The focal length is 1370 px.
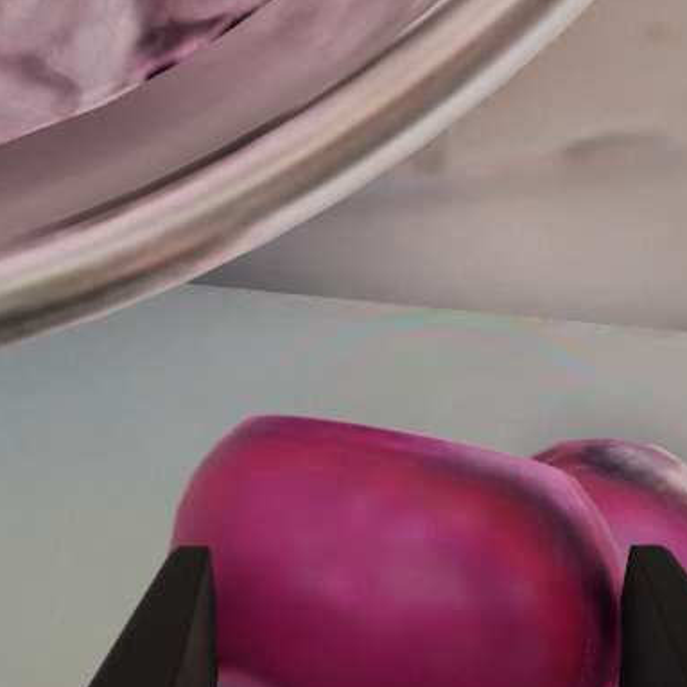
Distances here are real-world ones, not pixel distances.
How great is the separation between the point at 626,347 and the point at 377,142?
9.4cm

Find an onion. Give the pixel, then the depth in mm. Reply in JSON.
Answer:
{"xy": [400, 562], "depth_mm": 119}

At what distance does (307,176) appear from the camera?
0.505 ft

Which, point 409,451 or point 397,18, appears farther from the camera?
point 397,18

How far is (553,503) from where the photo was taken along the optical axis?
125 mm

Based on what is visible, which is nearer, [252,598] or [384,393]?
[252,598]

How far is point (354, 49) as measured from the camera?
0.176m

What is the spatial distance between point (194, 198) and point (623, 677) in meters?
0.069

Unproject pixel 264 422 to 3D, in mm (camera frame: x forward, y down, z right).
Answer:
(134, 8, -8)

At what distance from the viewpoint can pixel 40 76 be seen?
187 millimetres

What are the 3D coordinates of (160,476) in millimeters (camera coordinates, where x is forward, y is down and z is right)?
(234, 22, -31)

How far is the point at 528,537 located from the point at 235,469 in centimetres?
2.9

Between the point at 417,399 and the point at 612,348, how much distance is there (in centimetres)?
3.4

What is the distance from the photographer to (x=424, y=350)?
0.770ft

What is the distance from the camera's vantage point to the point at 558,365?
0.234 m

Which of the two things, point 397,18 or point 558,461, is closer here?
point 397,18

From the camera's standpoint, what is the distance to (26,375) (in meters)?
0.236

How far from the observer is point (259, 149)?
0.508 feet
